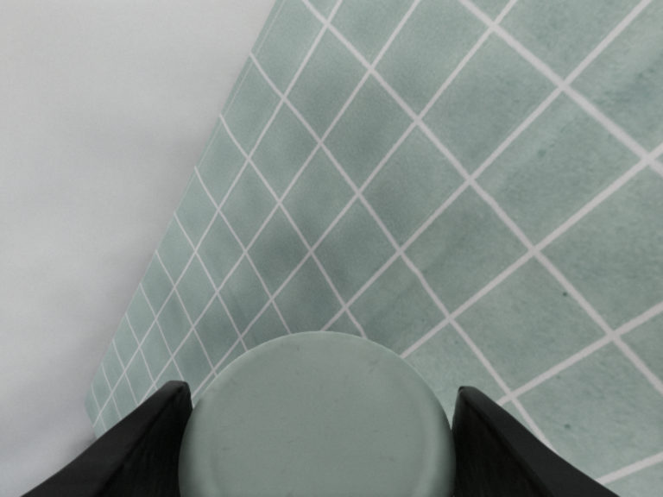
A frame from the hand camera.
[request] Camera distance of the spot at (119, 231)?
(1) 0.342 meters (2) 0.653 meters
[reply] 1
[request] Does the spot at (633, 209) lie beyond 0.3 meters of the camera?
(1) No (2) Yes
[reply] 1
[request] Distance, the spot at (564, 306) to the spot at (633, 209)?
(1) 0.007 meters (2) 0.023 meters (3) 0.012 meters (4) 0.042 meters
[reply] 4
